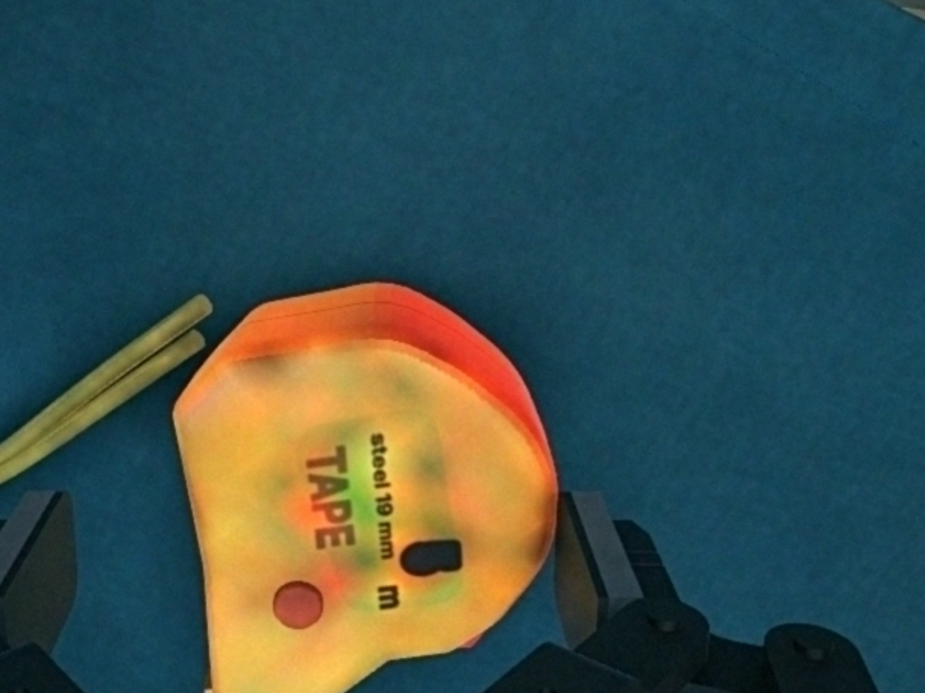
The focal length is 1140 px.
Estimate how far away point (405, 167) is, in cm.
22.0
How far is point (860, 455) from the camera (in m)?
0.23
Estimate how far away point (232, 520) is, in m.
0.20
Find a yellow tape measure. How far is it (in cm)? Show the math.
Position in the image: (335, 472)
Edge pixels: (347, 288), (388, 659)
Size in the image = sqrt((388 - 347)^2 + (659 - 288)^2) = 373 px
Physical size: about 6.9 cm
Distance from the camera = focal length * physical size / size in the image = 1140 * 6.9 / 373 = 21.1 cm
